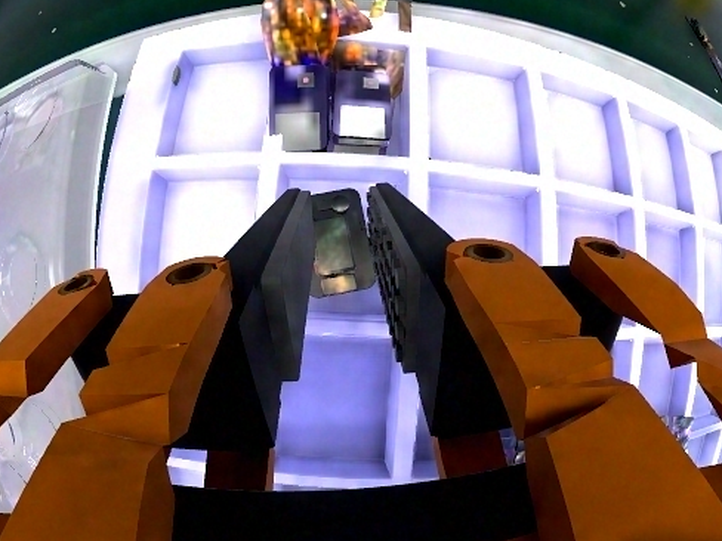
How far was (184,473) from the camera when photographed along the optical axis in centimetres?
12.6

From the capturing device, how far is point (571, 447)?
1.5 cm

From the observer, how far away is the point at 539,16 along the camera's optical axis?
0.159m

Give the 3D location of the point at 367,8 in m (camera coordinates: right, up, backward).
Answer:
(0.003, 0.134, -0.146)

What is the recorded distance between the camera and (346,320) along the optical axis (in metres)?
0.121

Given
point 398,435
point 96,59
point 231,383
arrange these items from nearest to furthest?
point 231,383 → point 398,435 → point 96,59

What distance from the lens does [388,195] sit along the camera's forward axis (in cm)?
8.9

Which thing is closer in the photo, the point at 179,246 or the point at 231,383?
the point at 231,383

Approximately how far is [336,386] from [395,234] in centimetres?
8.6

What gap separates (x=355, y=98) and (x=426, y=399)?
0.118 meters

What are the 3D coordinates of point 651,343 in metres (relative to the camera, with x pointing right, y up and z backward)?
(0.150, -0.035, -0.137)

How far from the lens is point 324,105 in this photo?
0.412ft

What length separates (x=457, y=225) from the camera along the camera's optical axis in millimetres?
137

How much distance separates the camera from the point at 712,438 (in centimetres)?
12.8

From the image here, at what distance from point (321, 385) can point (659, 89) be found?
0.872 feet

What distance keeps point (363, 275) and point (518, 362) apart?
11.1 cm
